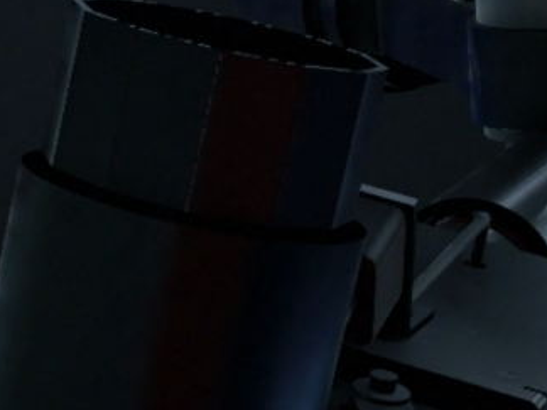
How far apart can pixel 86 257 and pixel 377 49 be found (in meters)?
0.480

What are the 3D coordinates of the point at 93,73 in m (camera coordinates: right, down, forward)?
(-0.028, -0.021, 0.401)

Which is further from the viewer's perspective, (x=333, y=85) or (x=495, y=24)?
(x=495, y=24)

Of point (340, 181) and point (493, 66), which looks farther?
point (493, 66)

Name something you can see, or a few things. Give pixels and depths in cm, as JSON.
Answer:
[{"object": "black thermos", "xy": [164, 113], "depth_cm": 39.4}]

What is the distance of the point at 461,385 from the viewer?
0.505 metres

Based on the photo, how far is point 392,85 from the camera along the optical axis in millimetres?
878

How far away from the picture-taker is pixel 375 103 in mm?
414

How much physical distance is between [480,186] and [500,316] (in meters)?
0.088

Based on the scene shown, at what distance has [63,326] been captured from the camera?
40.0 centimetres

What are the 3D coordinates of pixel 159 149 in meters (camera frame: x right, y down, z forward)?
(-0.017, -0.009, 0.395)

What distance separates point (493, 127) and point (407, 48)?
129mm

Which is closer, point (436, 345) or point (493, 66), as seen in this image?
point (436, 345)

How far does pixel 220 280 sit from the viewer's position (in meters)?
0.394

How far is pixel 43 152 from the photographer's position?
1.371 feet

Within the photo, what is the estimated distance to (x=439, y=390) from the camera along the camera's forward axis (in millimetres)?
507

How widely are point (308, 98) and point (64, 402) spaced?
0.199 ft

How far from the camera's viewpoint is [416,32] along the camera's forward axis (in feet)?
2.705
